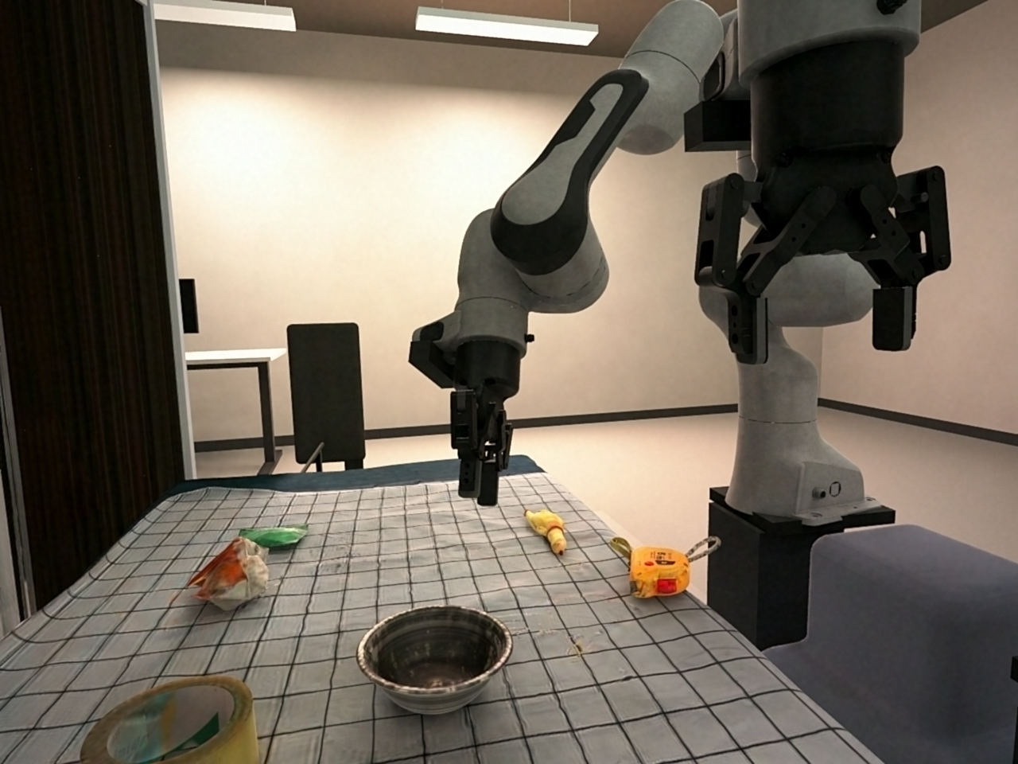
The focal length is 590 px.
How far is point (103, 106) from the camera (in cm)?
127.1
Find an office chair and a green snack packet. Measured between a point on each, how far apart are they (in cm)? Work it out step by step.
Office chair: at (336, 415), depth ≈ 187.5 cm
Green snack packet: at (267, 536), depth ≈ 82.5 cm
Difference across the image ≈ 23.8 cm
Depth difference = 187.5 - 82.5 = 105.0 cm
Distance = √(difference across the image² + depth difference²) = √(23.8² + 105.0²) = 107.7 cm
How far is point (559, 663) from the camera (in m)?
0.545
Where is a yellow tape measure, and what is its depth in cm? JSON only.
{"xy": [672, 565], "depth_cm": 66.0}
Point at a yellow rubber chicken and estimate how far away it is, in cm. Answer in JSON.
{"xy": [549, 520], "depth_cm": 83.9}
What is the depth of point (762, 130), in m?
0.326
